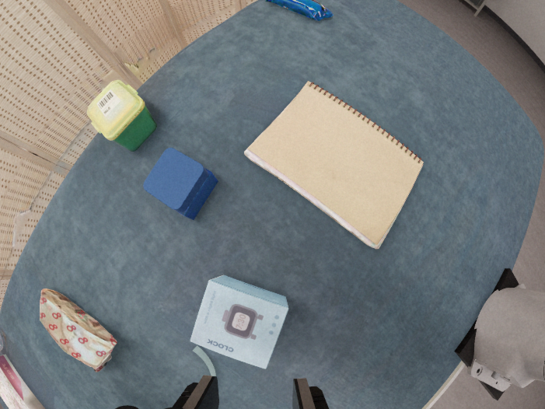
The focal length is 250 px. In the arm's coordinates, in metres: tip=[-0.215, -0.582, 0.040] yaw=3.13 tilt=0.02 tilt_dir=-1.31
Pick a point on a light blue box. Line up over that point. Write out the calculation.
Light blue box: at (235, 322)
Where the gripper would land: (264, 333)
Gap right in the picture: about -0.028 m
Gap up in the picture: about 0.012 m
Picture right, in the arm's axes = (cos(yaw), sin(yaw)) = (cos(3.13), sin(3.13)) = (-1.000, 0.012)
Picture up, in the arm's axes = (-sin(yaw), cos(yaw)) = (-0.012, -1.000)
Move = gap right * picture right + gap up * picture up = -0.028 * (-1.000, 0.012) + 0.012 * (-0.012, -1.000) = (0.028, -0.012) m
Target = tip + move = (-0.215, -0.582) + (0.028, -0.012) = (-0.187, -0.594) m
Length of the move = sqrt(0.028^2 + (-0.012)^2) = 0.030 m
Lined up already (within 0.02 m)? 0.030 >= 0.02, so no
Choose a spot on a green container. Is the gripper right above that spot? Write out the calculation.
Green container: at (134, 128)
Where the gripper would land: (264, 333)
Gap right in the picture: about -0.180 m
Gap up in the picture: about 0.242 m
Picture right, in the arm's axes = (cos(yaw), sin(yaw)) = (cos(3.13), sin(3.13)) = (-1.000, 0.012)
Picture up, in the arm's axes = (-sin(yaw), cos(yaw)) = (-0.012, -1.000)
Move = gap right * picture right + gap up * picture up = -0.180 * (-1.000, 0.012) + 0.242 * (-0.012, -1.000) = (0.177, -0.244) m
Target = tip + move = (-0.215, -0.582) + (0.177, -0.244) = (-0.038, -0.826) m
Length of the move = sqrt(0.177^2 + (-0.244)^2) = 0.301 m
Lined up (within 0.02 m)? 0.301 >= 0.02, so no
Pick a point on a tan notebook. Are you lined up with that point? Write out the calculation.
Tan notebook: at (353, 158)
Where the gripper would land: (264, 333)
Gap right in the picture: about 0.115 m
Gap up in the picture: about 0.202 m
Picture right, in the arm's axes = (cos(yaw), sin(yaw)) = (cos(3.13), sin(3.13)) = (-1.000, 0.012)
Picture up, in the arm's axes = (-sin(yaw), cos(yaw)) = (-0.012, -1.000)
Move = gap right * picture right + gap up * picture up = 0.115 * (-1.000, 0.012) + 0.202 * (-0.012, -1.000) = (-0.117, -0.201) m
Target = tip + move = (-0.215, -0.582) + (-0.117, -0.201) = (-0.332, -0.783) m
Length of the move = sqrt((-0.117)^2 + (-0.201)^2) = 0.233 m
Lined up (within 0.02 m)? 0.233 >= 0.02, so no
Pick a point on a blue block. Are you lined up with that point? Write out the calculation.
Blue block: at (171, 179)
Where the gripper would land: (264, 333)
Gap right in the picture: about -0.106 m
Gap up in the picture: about 0.160 m
Picture right, in the arm's axes = (cos(yaw), sin(yaw)) = (cos(3.13), sin(3.13)) = (-1.000, 0.012)
Picture up, in the arm's axes = (-sin(yaw), cos(yaw)) = (-0.012, -1.000)
Move = gap right * picture right + gap up * picture up = -0.106 * (-1.000, 0.012) + 0.160 * (-0.012, -1.000) = (0.104, -0.161) m
Target = tip + move = (-0.215, -0.582) + (0.104, -0.161) = (-0.111, -0.743) m
Length of the move = sqrt(0.104^2 + (-0.161)^2) = 0.192 m
Lined up (within 0.02 m)? 0.192 >= 0.02, so no
